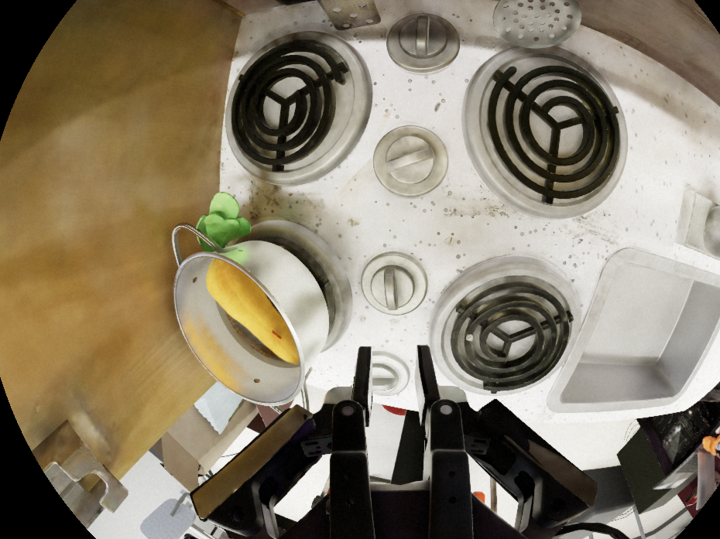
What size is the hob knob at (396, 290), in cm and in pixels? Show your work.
True size: about 3.4 cm
Edge pixels: (376, 270), (408, 302)
Apparent size = sqrt((408 - 376)^2 + (302 - 270)^2) = 45 px
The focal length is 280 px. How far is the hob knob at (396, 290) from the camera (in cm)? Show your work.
Depth = focal length * true size / apparent size = 280 * 3.4 / 45 = 21.2 cm
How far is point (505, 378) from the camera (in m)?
0.21
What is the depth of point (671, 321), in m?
0.23
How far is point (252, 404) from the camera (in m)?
0.81
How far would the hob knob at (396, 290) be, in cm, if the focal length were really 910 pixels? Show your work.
Depth = focal length * true size / apparent size = 910 * 3.4 / 45 = 68.8 cm
